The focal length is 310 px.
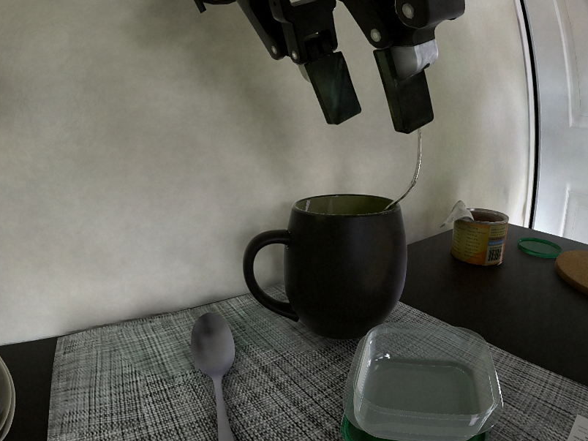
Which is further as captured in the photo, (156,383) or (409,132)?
(156,383)

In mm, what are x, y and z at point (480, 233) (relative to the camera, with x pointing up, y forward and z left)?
(-16, 359, -247)

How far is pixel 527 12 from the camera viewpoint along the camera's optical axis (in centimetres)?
63.1

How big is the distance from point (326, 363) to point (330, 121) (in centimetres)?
17.3

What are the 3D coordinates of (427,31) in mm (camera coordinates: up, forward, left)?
(70, 92, -50)

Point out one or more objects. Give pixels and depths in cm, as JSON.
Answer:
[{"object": "black mug", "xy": [336, 295], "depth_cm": 21.4}, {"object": "silver utensil", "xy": [220, 344], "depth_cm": 23.2}, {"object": "opened food can", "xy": [485, 243], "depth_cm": 35.7}, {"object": "green round lid", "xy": [524, 246], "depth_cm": 41.7}, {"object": "clear food container", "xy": [429, 396], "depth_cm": 16.5}, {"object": "round cork trivet", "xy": [583, 270], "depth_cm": 29.0}]

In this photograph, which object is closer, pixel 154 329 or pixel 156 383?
pixel 156 383

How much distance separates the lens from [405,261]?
0.231 m

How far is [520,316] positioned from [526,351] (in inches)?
2.37

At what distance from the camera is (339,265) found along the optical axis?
20.9 centimetres

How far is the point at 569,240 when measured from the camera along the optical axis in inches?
16.79

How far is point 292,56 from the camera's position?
14.9 cm

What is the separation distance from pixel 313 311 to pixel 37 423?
229 mm

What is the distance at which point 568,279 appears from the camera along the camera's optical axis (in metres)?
0.283

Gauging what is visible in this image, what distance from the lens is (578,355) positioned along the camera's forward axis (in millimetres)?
169

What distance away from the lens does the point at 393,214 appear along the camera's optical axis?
0.709ft

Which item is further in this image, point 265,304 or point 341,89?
point 265,304

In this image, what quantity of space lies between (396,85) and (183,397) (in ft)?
0.733
